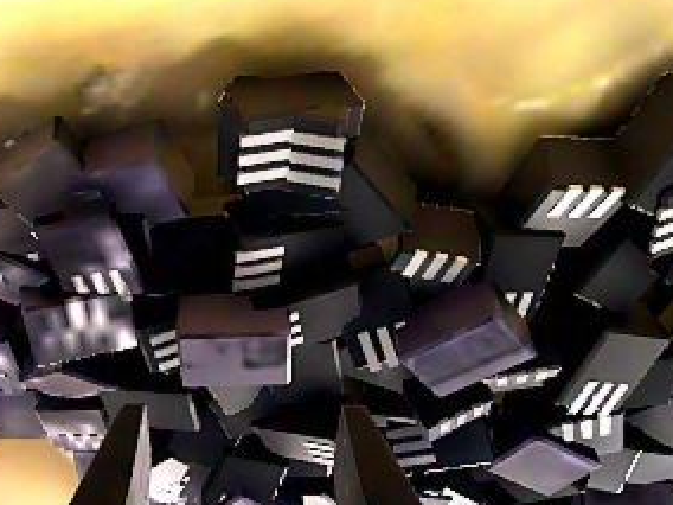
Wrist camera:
Does the spot at pixel (361, 276) lie beyond 10 centimetres of the camera? Reply YES or NO.

YES

How far away from the viewer does the spot at pixel (114, 250) sit? Tell me briefly.

It's roughly 11.8 centimetres from the lens.

6 centimetres: is the spot at pixel (532, 200) farther than that from the camera? Reply YES or NO.

YES

Figure out whether the spot at pixel (259, 48) or the spot at pixel (624, 356) is nearer the camera. Tell me briefly.

The spot at pixel (259, 48), by the look of it.

Give me the range from the camera to the spot at pixel (5, 446). Tell me briefly.

I'd estimate 17.4 centimetres.

From where this photo was taken, how far away is the spot at pixel (366, 190)? Tell me briefly.

Close to 11.7 centimetres.

In the actual world, the spot at pixel (366, 190) is how far from the spot at pixel (259, 48)? Tell me briefly.

Approximately 2.4 centimetres.

